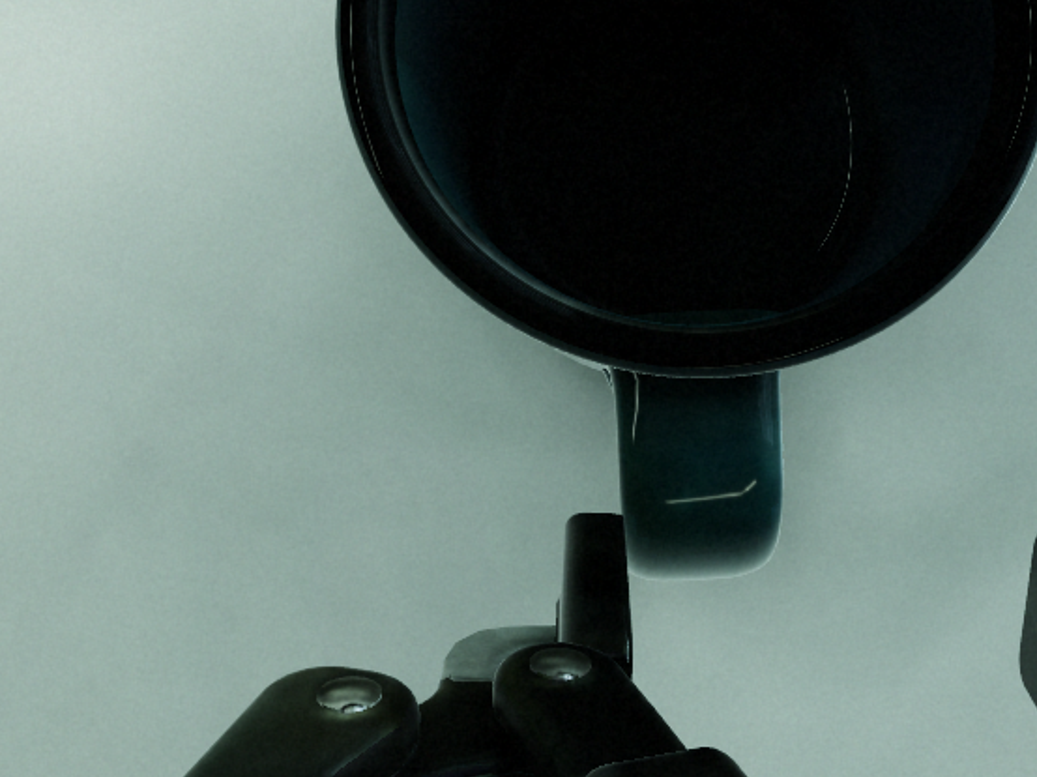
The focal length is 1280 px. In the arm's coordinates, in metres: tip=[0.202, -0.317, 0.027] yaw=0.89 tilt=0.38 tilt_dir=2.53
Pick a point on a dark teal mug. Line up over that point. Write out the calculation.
Dark teal mug: at (775, 43)
Spot straight below the gripper: (743, 542)
Gap right in the image ≈ 0.003 m
Gap up in the image ≈ 0.104 m
Image right, in the arm's axes = (cos(yaw), sin(yaw)) = (cos(0.89), sin(0.89)) = (0.629, 0.777)
Image up, in the arm's axes = (-sin(yaw), cos(yaw)) = (-0.777, 0.629)
Move = gap right × image right + gap up × image up = 0.003 × (0.629, 0.777) + 0.104 × (-0.777, 0.629) = (-0.079, 0.068) m
Target = tip + move = (0.202, -0.317) + (-0.079, 0.068) = (0.123, -0.249) m
Length of the move = √((-0.079)² + 0.068²) = 0.104 m
Lined up before moving (within 0.02 m)? 0.104 ≥ 0.02, so no
